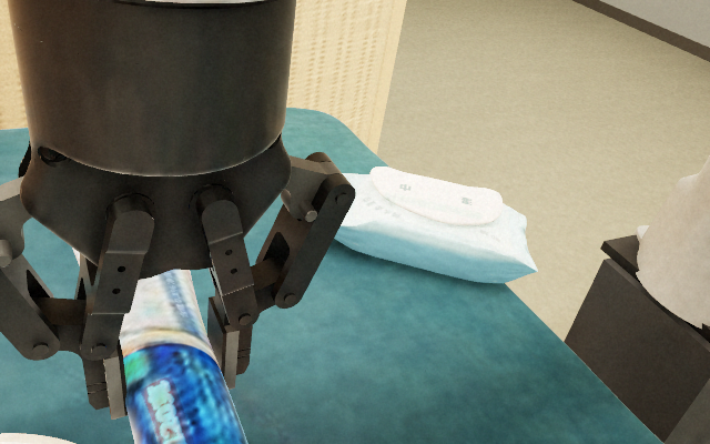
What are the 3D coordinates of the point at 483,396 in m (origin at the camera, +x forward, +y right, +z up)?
(0.442, 0.092, -0.125)

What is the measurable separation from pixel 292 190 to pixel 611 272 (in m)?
0.477

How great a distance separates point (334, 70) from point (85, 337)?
1.148 m

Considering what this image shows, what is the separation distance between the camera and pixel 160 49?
0.142m

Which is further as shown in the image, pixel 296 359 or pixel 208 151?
pixel 296 359

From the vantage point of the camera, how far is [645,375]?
58.8 centimetres

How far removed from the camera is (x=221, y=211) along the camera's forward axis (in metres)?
0.197

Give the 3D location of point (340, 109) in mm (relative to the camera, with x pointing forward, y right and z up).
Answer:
(1367, -33, 250)

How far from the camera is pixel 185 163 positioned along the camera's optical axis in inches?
6.35

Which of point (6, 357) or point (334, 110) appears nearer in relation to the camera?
point (6, 357)

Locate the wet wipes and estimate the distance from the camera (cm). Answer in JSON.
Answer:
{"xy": [463, 229], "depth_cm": 52.8}

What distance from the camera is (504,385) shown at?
17.87 inches

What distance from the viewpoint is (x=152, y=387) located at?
8.86 inches

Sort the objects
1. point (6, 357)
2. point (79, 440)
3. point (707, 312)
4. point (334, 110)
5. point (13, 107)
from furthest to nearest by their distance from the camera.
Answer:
point (334, 110)
point (13, 107)
point (707, 312)
point (6, 357)
point (79, 440)

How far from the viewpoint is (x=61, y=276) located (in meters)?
0.476

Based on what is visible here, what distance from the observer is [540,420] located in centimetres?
43.3

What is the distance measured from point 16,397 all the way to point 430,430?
0.868 ft

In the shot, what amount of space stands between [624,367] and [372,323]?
0.944 ft
